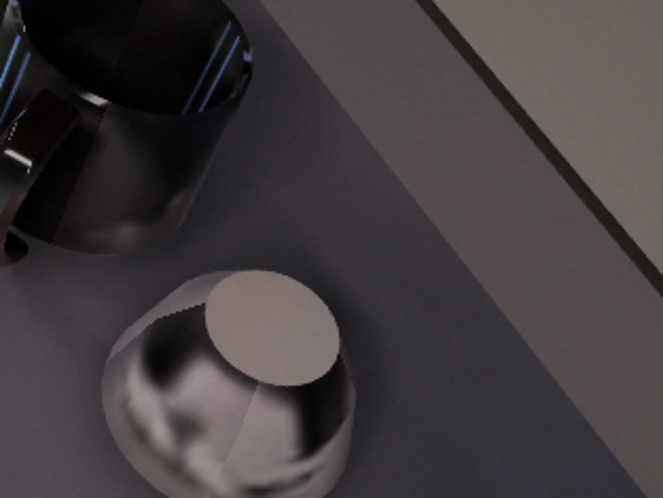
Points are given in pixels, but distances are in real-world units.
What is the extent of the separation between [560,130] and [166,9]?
370 mm

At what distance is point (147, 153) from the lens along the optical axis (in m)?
0.58

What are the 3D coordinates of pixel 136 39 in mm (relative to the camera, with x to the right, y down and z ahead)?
(-68, -73, 648)

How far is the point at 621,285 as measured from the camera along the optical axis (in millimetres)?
273

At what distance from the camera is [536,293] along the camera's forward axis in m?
0.29

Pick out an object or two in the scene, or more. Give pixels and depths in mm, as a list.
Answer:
- mug (109,32): 647 mm
- small bowl (261,382): 559 mm

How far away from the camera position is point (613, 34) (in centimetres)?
30.4

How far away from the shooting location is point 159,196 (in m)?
0.60

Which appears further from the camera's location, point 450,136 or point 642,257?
point 450,136

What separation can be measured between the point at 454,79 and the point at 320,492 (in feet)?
1.06

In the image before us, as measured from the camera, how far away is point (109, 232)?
0.61 metres

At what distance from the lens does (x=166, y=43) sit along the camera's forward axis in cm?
64.5

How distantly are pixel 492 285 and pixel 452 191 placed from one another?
16 mm

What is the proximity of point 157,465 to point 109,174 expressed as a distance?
3.68 inches

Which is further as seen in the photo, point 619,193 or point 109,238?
point 109,238

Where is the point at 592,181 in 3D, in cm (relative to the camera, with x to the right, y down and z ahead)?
(3.9, -1.0, 27.9)

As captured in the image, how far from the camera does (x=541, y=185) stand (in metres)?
0.28

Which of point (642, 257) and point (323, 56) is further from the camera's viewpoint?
point (323, 56)
